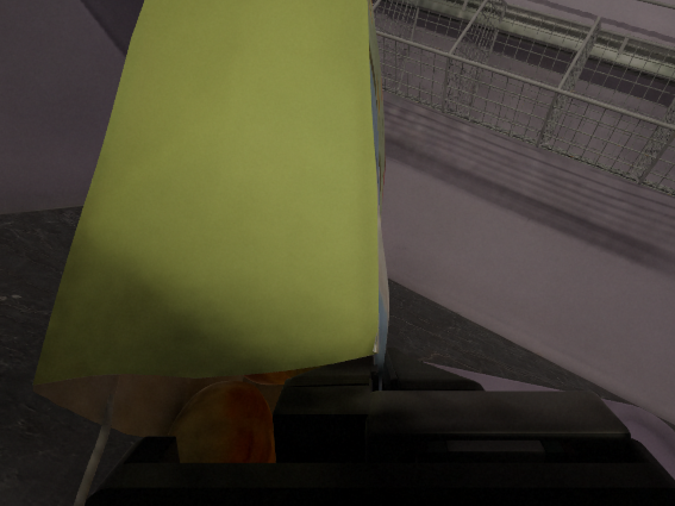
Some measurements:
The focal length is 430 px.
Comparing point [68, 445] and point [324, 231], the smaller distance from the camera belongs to point [324, 231].
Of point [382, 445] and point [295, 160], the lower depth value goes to point [382, 445].
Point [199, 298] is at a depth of 134 mm.
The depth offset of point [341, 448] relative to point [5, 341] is -270 mm.
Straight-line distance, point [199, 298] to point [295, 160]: 56 mm.
